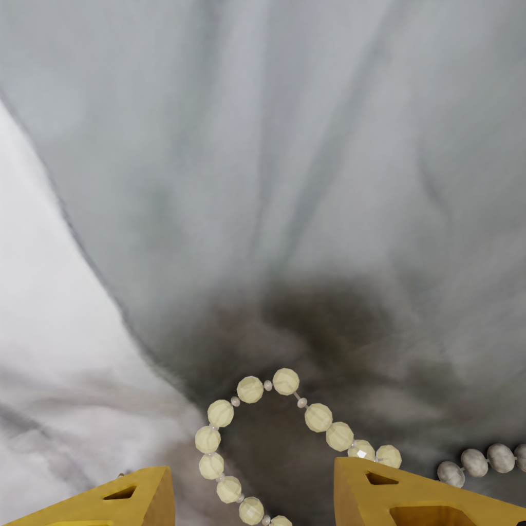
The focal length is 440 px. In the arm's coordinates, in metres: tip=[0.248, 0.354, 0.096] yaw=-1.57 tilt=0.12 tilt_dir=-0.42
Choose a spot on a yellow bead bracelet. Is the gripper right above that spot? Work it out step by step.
Yellow bead bracelet: pixel (209, 439)
Spot straight below the gripper: (245, 374)
Gap right in the image ≈ -0.012 m
Gap up in the image ≈ -0.017 m
Image right, in the arm's axes = (cos(yaw), sin(yaw)) = (cos(-1.57), sin(-1.57)) = (0.001, -1.000)
Image up, in the arm's axes = (-sin(yaw), cos(yaw)) = (1.000, 0.001)
Move = gap right * image right + gap up * image up = -0.012 * (0.001, -1.000) + (-0.017) * (1.000, 0.001) = (-0.017, 0.012) m
Goal = tip + move = (0.248, 0.354) + (-0.017, 0.012) = (0.231, 0.366) m
Distance to move = sqrt((-0.017)^2 + 0.012^2) = 0.021 m
Lined up (within 0.02 m)? 0.021 >= 0.02, so no
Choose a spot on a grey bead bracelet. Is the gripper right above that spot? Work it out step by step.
Grey bead bracelet: pixel (501, 464)
Spot straight below the gripper: (245, 374)
Gap right in the image ≈ 0.076 m
Gap up in the image ≈ -0.029 m
Image right, in the arm's axes = (cos(yaw), sin(yaw)) = (cos(-1.57), sin(-1.57)) = (0.001, -1.000)
Image up, in the arm's axes = (-sin(yaw), cos(yaw)) = (1.000, 0.001)
Move = gap right * image right + gap up * image up = 0.076 * (0.001, -1.000) + (-0.029) * (1.000, 0.001) = (-0.029, -0.076) m
Goal = tip + move = (0.248, 0.354) + (-0.029, -0.076) = (0.219, 0.278) m
Distance to move = sqrt((-0.029)^2 + (-0.076)^2) = 0.081 m
Lined up (within 0.02 m)? 0.081 >= 0.02, so no
